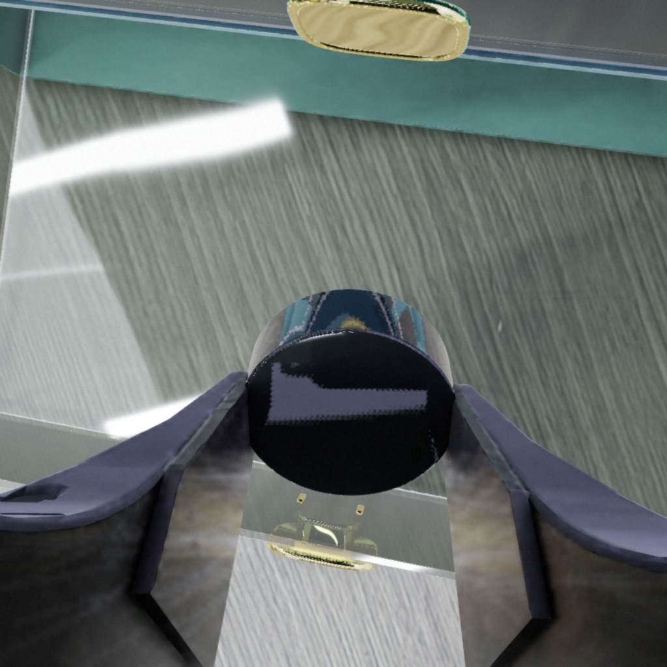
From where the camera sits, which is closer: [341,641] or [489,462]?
[489,462]

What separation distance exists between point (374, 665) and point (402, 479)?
17.1cm

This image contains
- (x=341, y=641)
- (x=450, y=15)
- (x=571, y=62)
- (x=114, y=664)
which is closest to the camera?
(x=114, y=664)

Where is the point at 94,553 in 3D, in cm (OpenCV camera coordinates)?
(-2.4, 2.2, 6.6)

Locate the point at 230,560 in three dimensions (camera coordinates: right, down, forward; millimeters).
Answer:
(-20, 45, 128)

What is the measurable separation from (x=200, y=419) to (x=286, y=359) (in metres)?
0.02

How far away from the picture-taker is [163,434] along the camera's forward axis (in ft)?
0.33

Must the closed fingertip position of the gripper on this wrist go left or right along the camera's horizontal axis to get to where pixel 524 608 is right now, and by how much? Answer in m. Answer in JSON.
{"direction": "right", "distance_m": 0.020}

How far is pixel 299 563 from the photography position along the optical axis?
0.28m

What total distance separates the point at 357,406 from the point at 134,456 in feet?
0.17

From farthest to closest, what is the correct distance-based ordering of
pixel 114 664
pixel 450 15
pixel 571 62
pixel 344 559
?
pixel 344 559 > pixel 571 62 > pixel 450 15 > pixel 114 664

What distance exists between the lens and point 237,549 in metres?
0.28

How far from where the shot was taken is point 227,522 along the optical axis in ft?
0.40

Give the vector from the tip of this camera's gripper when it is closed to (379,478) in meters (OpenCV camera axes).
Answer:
(0.007, 0.023, 0.001)

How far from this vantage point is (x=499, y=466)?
3.79 inches

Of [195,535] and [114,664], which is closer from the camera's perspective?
[114,664]

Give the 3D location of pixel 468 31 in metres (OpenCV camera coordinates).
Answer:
(0.028, -0.062, 0.135)

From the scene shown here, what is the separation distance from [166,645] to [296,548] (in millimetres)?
127

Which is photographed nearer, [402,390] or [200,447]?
[200,447]

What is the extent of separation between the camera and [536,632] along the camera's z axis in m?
0.08

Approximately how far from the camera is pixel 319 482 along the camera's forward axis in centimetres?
14.5

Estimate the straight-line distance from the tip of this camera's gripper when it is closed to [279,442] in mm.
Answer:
21

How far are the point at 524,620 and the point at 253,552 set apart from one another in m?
0.22

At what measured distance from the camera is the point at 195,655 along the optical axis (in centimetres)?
10.4

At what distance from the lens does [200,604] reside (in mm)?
105

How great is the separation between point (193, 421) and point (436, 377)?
4.8 centimetres

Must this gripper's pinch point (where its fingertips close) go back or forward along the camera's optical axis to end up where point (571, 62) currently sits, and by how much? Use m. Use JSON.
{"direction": "forward", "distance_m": 0.030}
